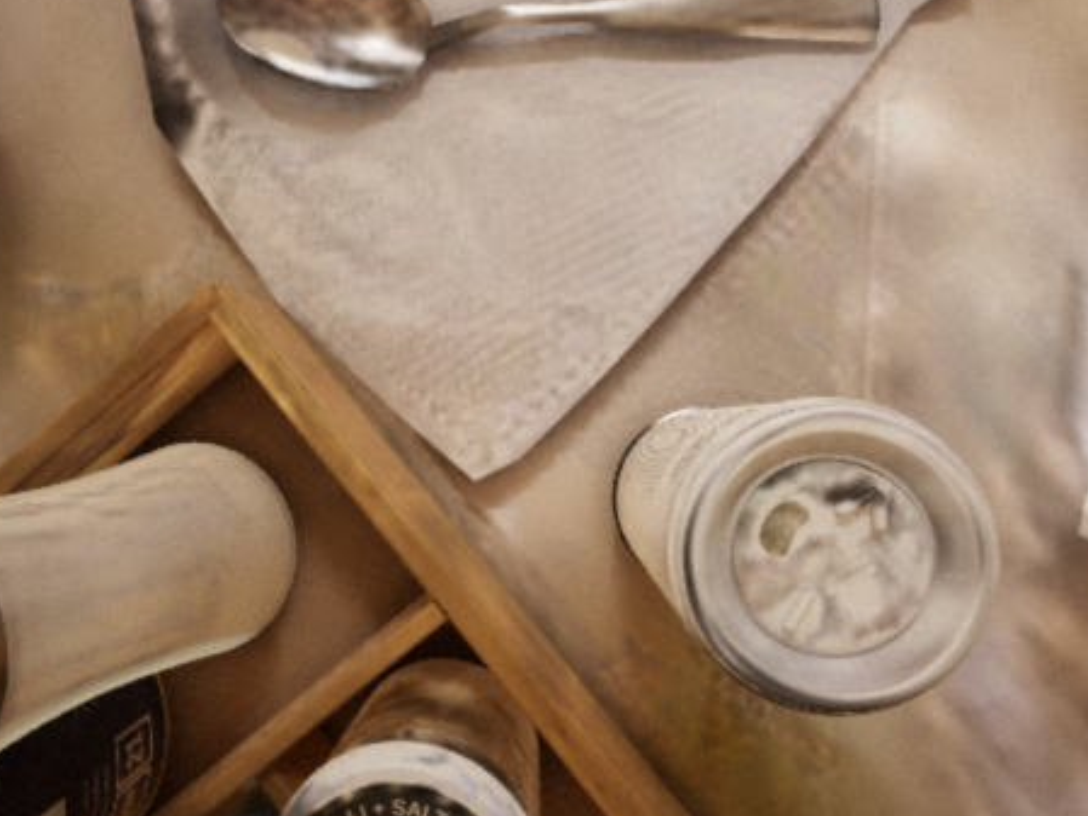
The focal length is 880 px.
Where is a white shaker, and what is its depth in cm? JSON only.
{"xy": [762, 546], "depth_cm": 14.3}
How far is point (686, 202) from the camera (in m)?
0.246
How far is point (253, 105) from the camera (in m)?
0.258
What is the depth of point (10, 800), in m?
0.182
